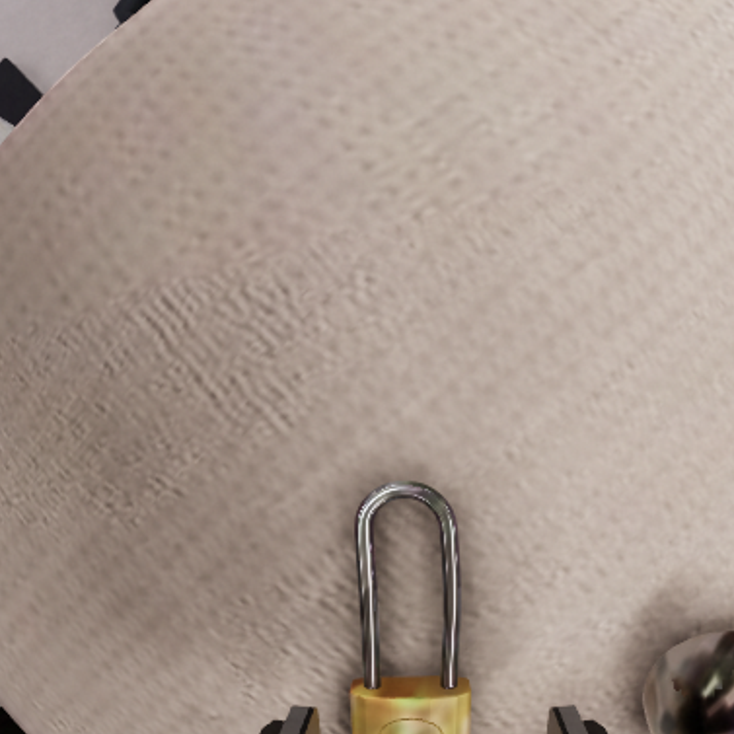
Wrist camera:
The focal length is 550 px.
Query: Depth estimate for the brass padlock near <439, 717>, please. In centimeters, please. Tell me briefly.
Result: From where the picture was taken, the brass padlock near <439, 717> is about 15.0 centimetres away.
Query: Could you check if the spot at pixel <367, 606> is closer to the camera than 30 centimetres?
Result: Yep.
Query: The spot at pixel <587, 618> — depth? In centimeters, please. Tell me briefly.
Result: Measured from the camera, the spot at pixel <587, 618> is 16.1 centimetres away.
